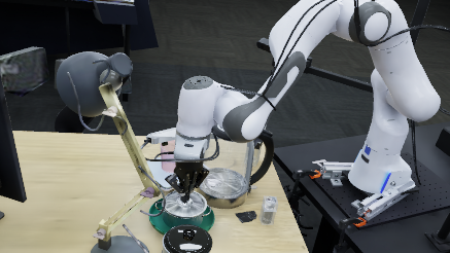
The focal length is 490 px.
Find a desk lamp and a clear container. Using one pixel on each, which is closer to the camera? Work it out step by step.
Desk lamp: at (90, 94), depth ≈ 106.5 cm
Clear container: at (271, 212), depth ≈ 137.7 cm
Compare the depths: 106.5 < 137.7
Closer to the camera: desk lamp
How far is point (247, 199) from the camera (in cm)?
150.0
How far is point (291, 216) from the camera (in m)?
1.451
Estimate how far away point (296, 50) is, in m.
1.149
